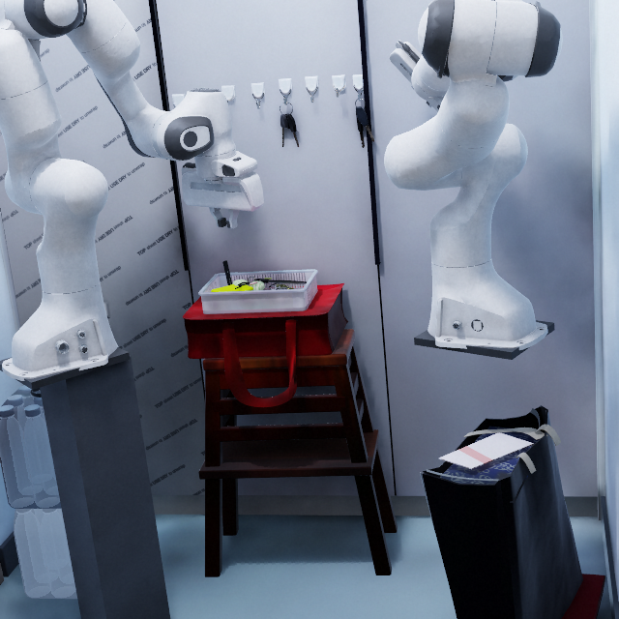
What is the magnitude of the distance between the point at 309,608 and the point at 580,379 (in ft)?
2.547

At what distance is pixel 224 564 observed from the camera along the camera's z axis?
8.543ft

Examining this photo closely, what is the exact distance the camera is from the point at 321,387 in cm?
264.9

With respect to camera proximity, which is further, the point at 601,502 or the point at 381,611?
the point at 601,502

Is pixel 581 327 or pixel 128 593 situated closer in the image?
pixel 128 593

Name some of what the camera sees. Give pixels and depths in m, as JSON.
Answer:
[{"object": "white plastic basket", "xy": [265, 296], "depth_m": 2.398}, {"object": "black bag", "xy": [532, 569], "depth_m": 2.001}, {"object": "keychain", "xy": [240, 282], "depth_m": 2.490}]

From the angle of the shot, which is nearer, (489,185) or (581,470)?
(489,185)

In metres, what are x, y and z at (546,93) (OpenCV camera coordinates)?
(0.490, -0.446, 2.352)

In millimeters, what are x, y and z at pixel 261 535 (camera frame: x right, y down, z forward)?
(-114, 539, 2720)

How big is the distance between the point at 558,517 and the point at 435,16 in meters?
0.959

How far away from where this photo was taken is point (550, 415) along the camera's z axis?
256.4cm

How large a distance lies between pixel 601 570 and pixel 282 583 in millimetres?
686

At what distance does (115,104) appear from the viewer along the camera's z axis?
228.9 cm

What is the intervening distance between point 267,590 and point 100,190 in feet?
3.189

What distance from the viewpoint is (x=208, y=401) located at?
2451 mm

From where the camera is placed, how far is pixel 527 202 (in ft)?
7.966

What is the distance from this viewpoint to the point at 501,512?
189.8 cm

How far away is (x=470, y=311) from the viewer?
206.0 cm
